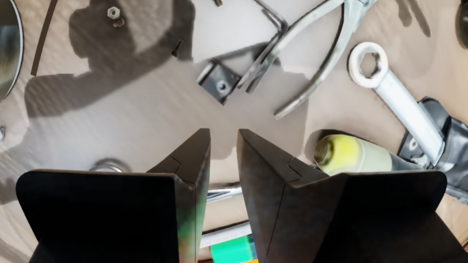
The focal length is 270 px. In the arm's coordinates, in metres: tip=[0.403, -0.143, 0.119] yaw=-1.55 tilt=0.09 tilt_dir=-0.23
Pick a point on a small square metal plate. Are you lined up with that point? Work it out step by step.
Small square metal plate: pixel (216, 76)
Where the gripper would land: (213, 101)
Gap right in the image ≈ 0.001 m
Gap up in the image ≈ 0.017 m
Image right, in the arm's axes = (cos(yaw), sin(yaw)) = (cos(-1.55), sin(-1.55)) = (0.021, -1.000)
Image up, in the arm's axes = (-sin(yaw), cos(yaw)) = (1.000, 0.021)
Move = gap right × image right + gap up × image up = 0.001 × (0.021, -1.000) + 0.017 × (1.000, 0.021) = (0.017, -0.001) m
Target = tip + move = (0.403, -0.143) + (0.017, -0.001) = (0.420, -0.144) m
Distance to move = √(0.017² + (-0.001)²) = 0.017 m
Lined up (within 0.02 m)? 0.017 < 0.02, so yes
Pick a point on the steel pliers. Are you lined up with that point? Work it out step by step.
Steel pliers: pixel (355, 1)
Where the gripper would land: (213, 101)
Gap right in the image ≈ 0.089 m
Gap up in the image ≈ 0.073 m
Image right, in the arm's axes = (cos(yaw), sin(yaw)) = (cos(-1.55), sin(-1.55)) = (0.021, -1.000)
Image up, in the arm's axes = (-sin(yaw), cos(yaw)) = (1.000, 0.021)
Move = gap right × image right + gap up × image up = 0.089 × (0.021, -1.000) + 0.073 × (1.000, 0.021) = (0.075, -0.087) m
Target = tip + move = (0.403, -0.143) + (0.075, -0.087) = (0.478, -0.230) m
Distance to move = √(0.075² + (-0.087)²) = 0.115 m
Lined up (within 0.02 m)? 0.115 ≥ 0.02, so no
